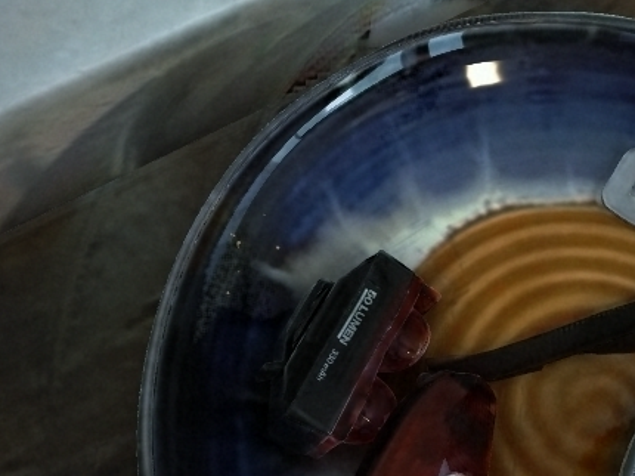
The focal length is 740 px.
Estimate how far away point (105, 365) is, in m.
0.260
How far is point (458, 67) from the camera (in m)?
0.283
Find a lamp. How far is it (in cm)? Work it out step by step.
Pixel: (381, 336)
Opposite edges: (290, 449), (402, 263)
Span in pixels = sqrt((402 - 290)^2 + (449 - 263)^2) = 217 px
Real span: about 6.6 cm
Depth = focal length * real span / span in pixels = 740 * 6.6 / 217 = 22.5 cm
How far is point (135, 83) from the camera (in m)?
0.279
